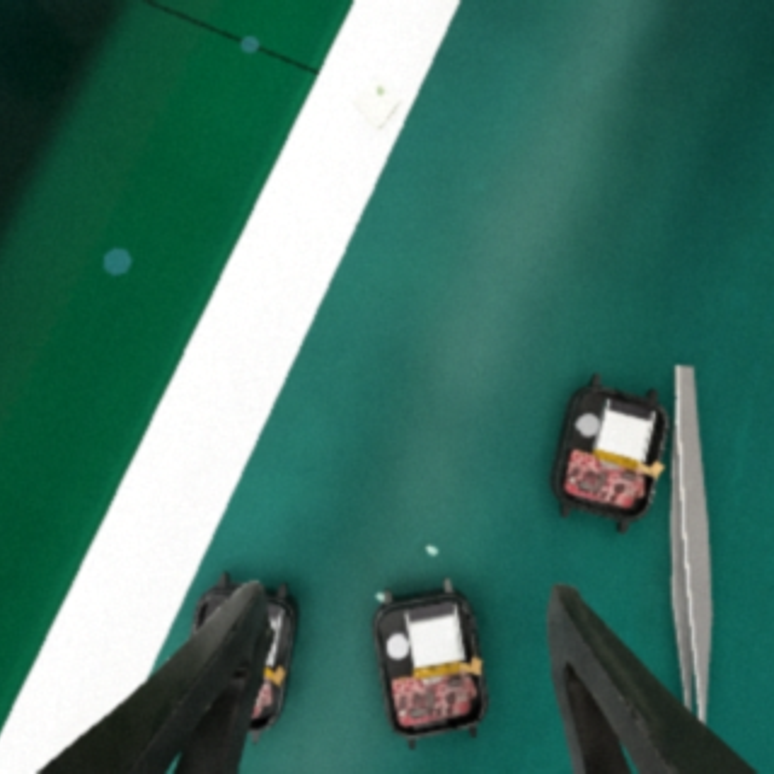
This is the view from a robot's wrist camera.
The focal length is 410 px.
EE-frame vertical error the off-white square at (380, 100) (cm; positive means down): -12
Up/down to aim the gripper at the spot at pixel (441, 361) (camera frame): up
end effector approach offset of the silver fine tipped tweezers at (697, 593) (cm): 4
lateral correction for the silver fine tipped tweezers at (697, 593): right
the off-white square at (380, 100) L/R of the jaws: left
